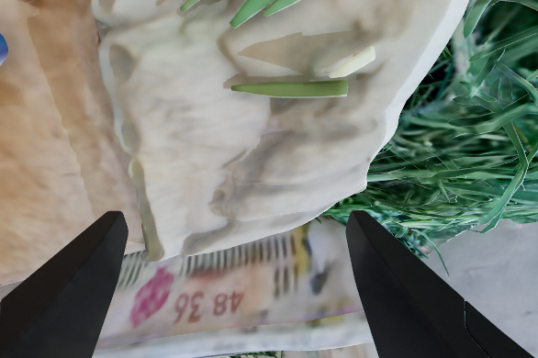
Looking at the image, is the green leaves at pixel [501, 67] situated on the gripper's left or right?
Should be right.
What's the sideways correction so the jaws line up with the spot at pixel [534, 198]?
It comes to 27.5 centimeters right.
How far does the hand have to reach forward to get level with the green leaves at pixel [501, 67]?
17.1 centimeters ahead.
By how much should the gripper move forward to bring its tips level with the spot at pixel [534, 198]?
14.4 centimeters forward.
